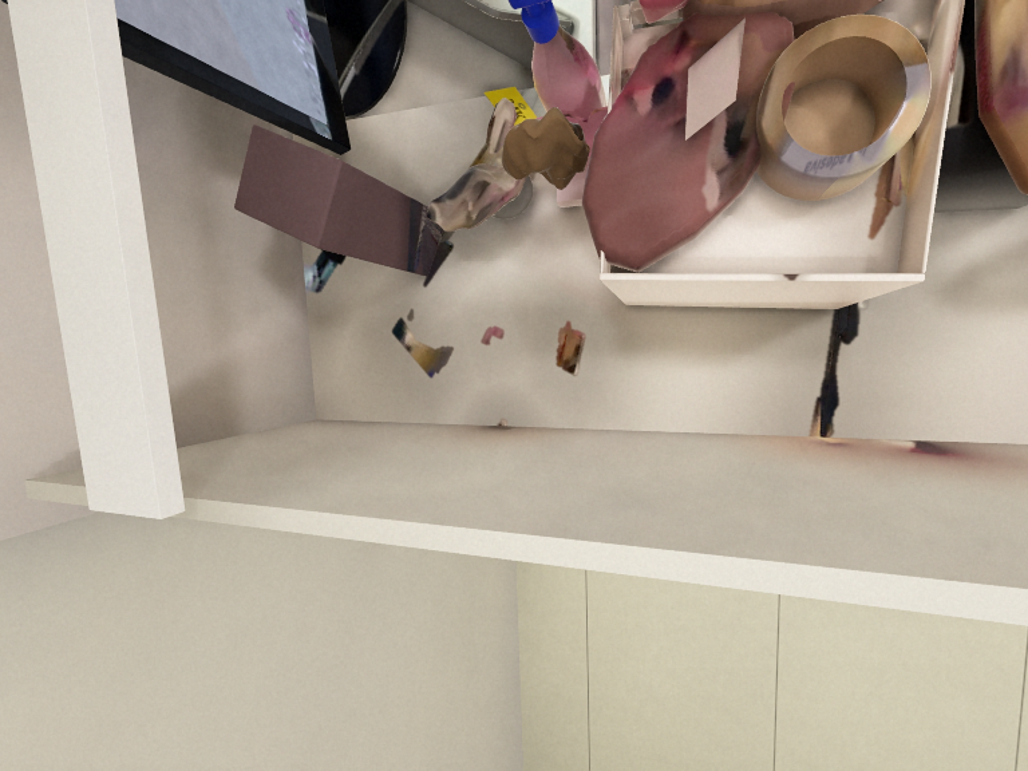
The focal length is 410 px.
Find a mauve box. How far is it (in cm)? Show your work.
Pixel: (283, 193)
Edges: (320, 248), (354, 167)
Size in the image = √((354 − 320)² + (248 − 167)²) = 88 px
Real size ≈ 8.9 cm
Depth = focal length × real size / size in the image = 410 × 8.9 / 88 = 41.5 cm
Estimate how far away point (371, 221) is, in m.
0.462
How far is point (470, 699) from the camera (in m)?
1.184
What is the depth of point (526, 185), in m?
0.526
